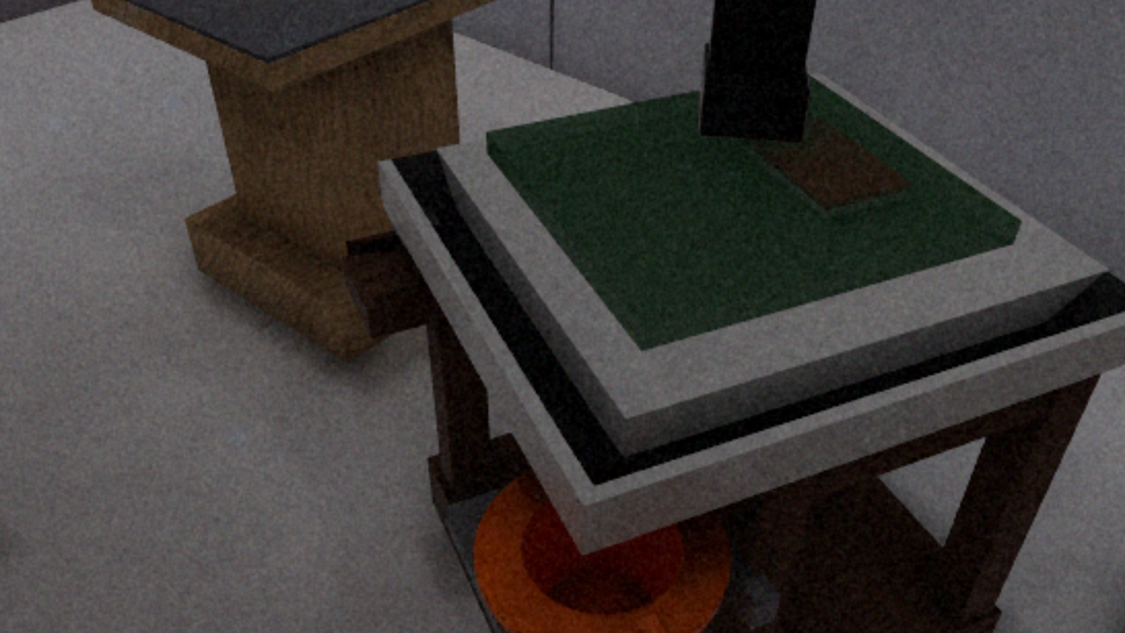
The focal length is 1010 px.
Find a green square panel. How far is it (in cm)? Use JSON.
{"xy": [740, 209], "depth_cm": 24.7}
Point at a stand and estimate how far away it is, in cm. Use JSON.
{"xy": [961, 361], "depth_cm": 23.1}
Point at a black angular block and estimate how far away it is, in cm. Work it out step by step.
Position in the image: (767, 17)
Edges: (702, 55), (805, 63)
Apparent span = √((805 - 702)² + (63 - 55)²) = 103 px
Physical span ≈ 2.8 cm
Depth = focal length × physical span / apparent span = 1010 × 2.8 / 103 = 27.5 cm
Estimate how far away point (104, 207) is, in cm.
51.9
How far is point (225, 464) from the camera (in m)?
0.381
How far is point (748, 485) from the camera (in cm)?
20.1
